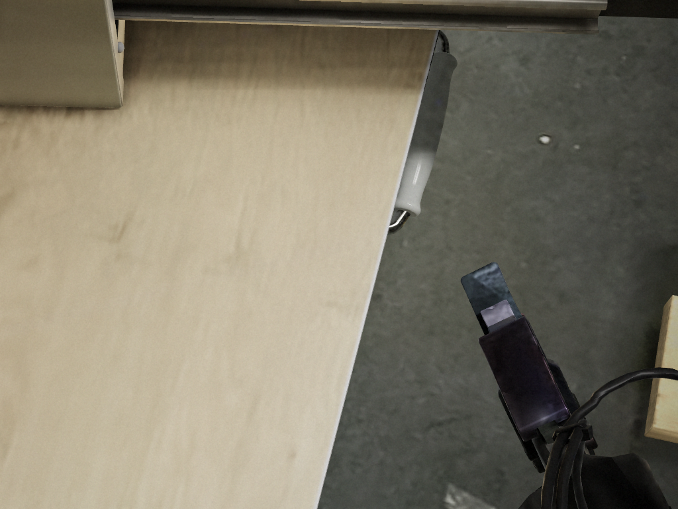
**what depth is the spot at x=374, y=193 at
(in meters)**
0.92 metres.

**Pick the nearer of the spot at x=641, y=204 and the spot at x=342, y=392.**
The spot at x=342, y=392.

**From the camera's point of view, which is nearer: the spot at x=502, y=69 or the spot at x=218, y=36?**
The spot at x=218, y=36.

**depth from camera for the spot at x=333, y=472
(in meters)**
1.77 metres.

